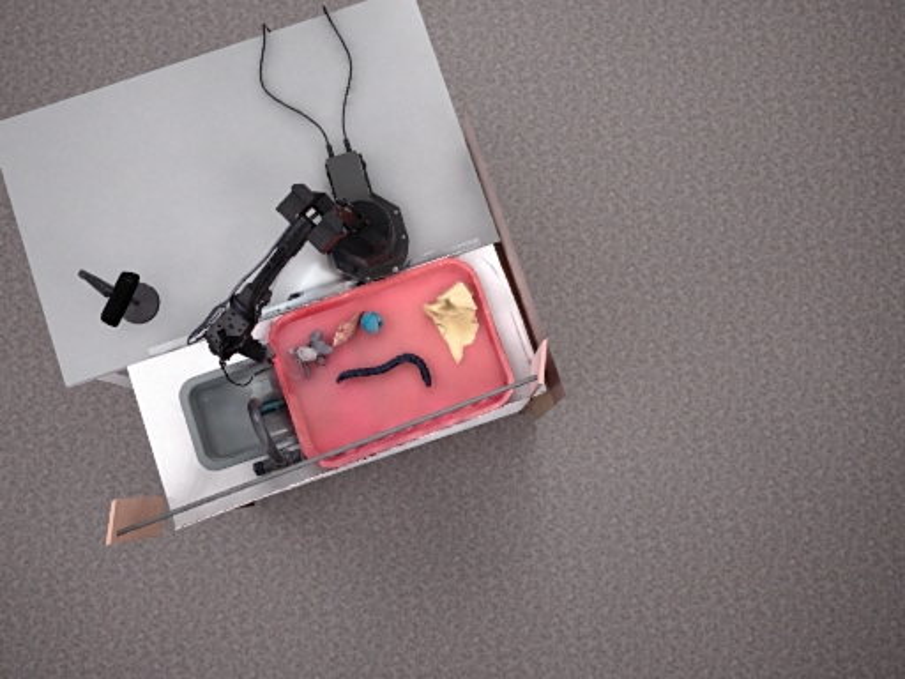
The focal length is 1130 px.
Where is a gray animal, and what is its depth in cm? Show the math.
Location: (308, 352)
Opposite edges: (298, 363), (326, 343)
Apparent size = √((326 − 298)² + (363 − 343)²) = 34 px
Actual size ≈ 6.3 cm
Depth = focal length × actual size ÷ apparent size = 1130 × 6.3 ÷ 34 = 209.4 cm
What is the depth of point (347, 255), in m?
2.08
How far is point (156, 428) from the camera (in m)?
2.11
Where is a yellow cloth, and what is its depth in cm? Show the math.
Location: (462, 306)
Opposite edges: (443, 293), (473, 340)
Apparent size = √((473 − 443)² + (340 − 293)²) = 56 px
Actual size ≈ 10.8 cm
Depth = focal length × actual size ÷ apparent size = 1130 × 10.8 ÷ 56 = 217.9 cm
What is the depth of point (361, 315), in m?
2.12
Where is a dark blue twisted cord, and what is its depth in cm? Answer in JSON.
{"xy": [396, 363], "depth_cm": 209.5}
